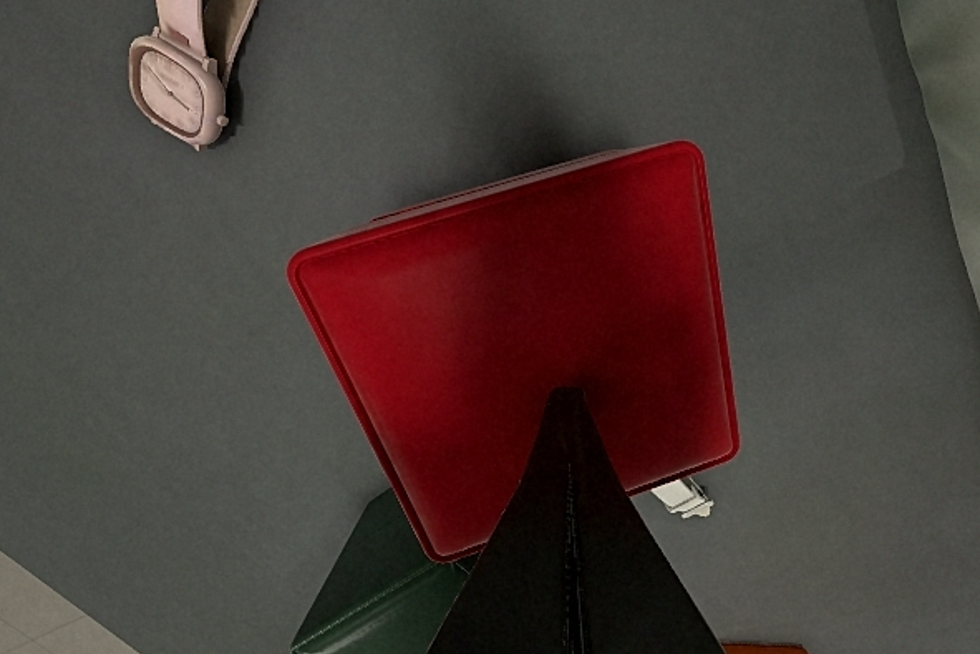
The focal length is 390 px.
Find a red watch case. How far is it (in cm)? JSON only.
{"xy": [635, 236], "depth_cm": 9.3}
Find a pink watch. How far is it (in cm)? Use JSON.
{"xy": [198, 68], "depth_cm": 14.4}
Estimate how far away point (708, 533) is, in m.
0.234
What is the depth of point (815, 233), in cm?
17.2
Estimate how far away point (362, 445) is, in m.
0.223
